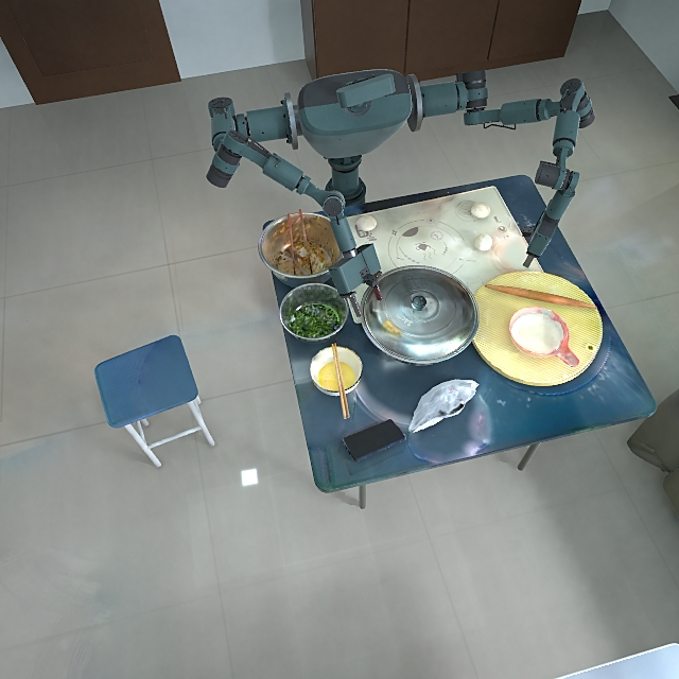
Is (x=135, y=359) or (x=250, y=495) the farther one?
(x=250, y=495)

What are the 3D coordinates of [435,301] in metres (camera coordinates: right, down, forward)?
(0.278, -0.109, 1.758)

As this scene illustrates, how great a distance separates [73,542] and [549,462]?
1887 mm

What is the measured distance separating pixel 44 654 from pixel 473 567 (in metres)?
1.556

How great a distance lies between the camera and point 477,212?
81.84 inches

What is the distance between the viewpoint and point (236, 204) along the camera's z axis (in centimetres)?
325.3

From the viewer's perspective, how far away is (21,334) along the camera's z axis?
284.4cm

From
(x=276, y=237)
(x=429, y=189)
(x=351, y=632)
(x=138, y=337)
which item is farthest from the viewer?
(x=429, y=189)

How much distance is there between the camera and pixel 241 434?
2.544 meters

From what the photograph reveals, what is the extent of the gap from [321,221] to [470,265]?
0.509 metres

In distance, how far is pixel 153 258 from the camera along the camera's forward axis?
3.069m

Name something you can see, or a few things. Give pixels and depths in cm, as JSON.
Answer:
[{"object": "pink flour bowl", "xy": [537, 332], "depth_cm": 178.3}, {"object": "brown wooden rolling pin", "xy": [530, 293], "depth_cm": 187.0}, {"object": "black rectangular block", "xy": [364, 449], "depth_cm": 164.8}, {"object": "blue stool", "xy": [139, 369], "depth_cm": 217.2}, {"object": "white plastic bag", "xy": [440, 408], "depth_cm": 164.2}, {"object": "steel pot lid", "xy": [414, 317], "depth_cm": 173.0}]

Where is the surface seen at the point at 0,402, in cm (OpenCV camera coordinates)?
(-148.4, 27.6, 265.6)

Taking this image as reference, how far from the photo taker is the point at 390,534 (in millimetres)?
2308

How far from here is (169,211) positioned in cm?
323.8

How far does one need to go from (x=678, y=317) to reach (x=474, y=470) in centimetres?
124.5

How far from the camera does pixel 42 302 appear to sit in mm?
2939
